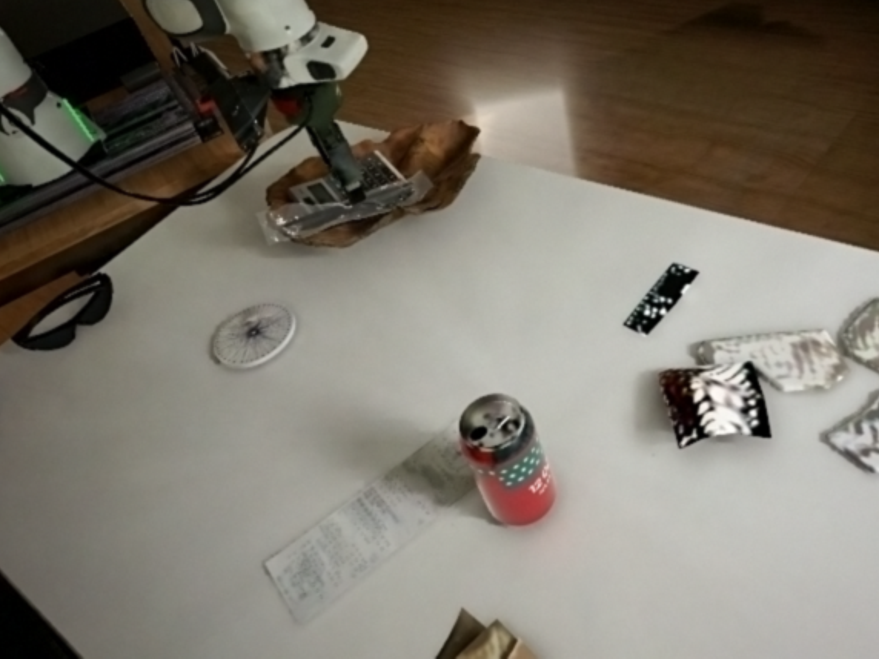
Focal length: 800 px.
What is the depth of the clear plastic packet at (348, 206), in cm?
102.1
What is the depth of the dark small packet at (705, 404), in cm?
73.4
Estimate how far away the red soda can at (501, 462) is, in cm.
67.4
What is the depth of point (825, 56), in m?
2.466
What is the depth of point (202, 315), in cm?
104.0
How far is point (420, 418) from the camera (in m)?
0.836
